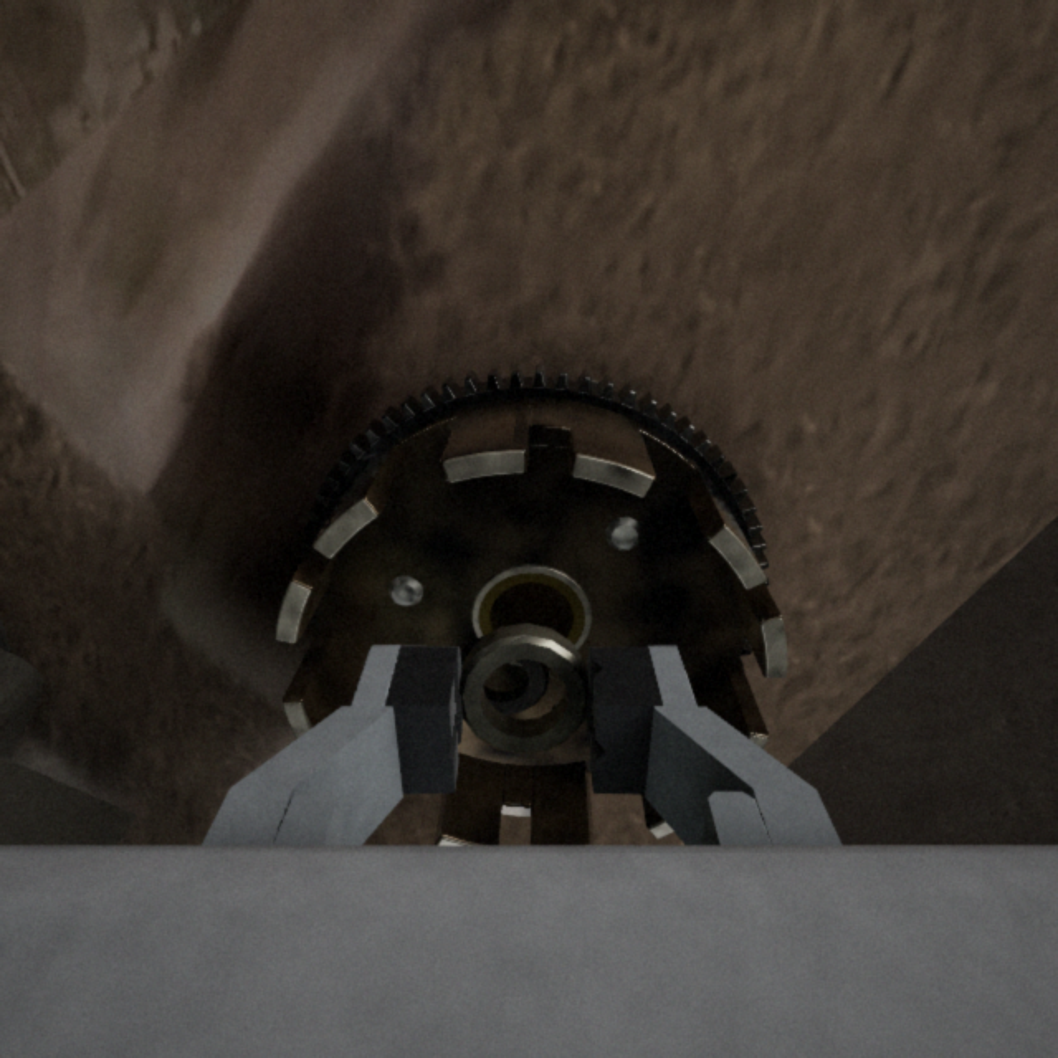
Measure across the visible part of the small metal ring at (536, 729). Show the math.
True span ~ 2.3 cm
Opposite edges: (513, 625), (534, 753)
Apparent span = sqrt((534 - 513)**2 + (753 - 625)**2) = 130 px
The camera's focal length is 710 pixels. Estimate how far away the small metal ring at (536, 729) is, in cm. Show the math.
Depth = focal length * true span / apparent span = 710 * 2.3 / 130 = 12.6 cm
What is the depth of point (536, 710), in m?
0.186
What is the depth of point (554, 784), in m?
0.188
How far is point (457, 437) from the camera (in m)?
0.137
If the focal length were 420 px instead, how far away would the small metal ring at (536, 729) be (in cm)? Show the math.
Depth = focal length * true span / apparent span = 420 * 2.3 / 130 = 7.4 cm
